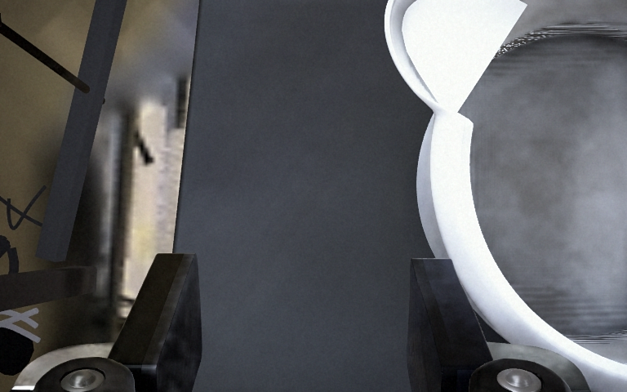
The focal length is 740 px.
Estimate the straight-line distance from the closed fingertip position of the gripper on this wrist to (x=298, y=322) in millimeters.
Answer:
225

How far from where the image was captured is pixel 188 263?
0.124 metres

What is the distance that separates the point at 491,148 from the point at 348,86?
0.077 meters

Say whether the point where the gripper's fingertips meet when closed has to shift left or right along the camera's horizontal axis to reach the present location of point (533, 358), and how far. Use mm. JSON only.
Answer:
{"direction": "right", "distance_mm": 32}

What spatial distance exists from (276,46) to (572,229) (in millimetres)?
163

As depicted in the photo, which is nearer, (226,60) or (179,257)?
(179,257)

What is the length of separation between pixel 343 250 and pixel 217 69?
0.358 feet

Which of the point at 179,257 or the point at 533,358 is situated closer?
the point at 533,358

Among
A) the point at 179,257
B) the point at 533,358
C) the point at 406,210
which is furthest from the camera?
the point at 406,210

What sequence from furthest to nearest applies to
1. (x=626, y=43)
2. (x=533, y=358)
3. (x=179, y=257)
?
(x=626, y=43) > (x=179, y=257) > (x=533, y=358)

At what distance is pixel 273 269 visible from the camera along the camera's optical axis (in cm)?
35.9

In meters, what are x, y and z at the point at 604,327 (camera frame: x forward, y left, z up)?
(0.310, -0.122, -0.055)

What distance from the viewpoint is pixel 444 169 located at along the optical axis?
7.40 inches

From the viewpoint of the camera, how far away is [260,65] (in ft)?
1.191

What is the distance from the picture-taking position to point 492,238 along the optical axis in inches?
12.54

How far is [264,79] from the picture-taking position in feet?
1.190

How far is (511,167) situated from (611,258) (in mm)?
56

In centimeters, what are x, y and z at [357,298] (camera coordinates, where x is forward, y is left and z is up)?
(35.1, -2.1, -4.9)

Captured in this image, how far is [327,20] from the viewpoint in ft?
1.176

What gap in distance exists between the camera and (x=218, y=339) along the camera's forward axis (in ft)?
1.188

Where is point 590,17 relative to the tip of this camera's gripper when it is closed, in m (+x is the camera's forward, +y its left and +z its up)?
(0.149, -0.108, 0.088)

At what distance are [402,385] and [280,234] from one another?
0.301 ft

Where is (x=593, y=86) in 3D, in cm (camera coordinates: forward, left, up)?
(31.3, -11.9, 4.6)

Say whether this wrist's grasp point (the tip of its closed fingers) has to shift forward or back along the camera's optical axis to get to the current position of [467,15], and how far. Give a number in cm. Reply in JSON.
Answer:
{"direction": "forward", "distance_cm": 6.9}

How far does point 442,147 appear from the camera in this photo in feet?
0.618

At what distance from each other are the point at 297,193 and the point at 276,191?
1.1cm

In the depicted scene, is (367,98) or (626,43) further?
(367,98)
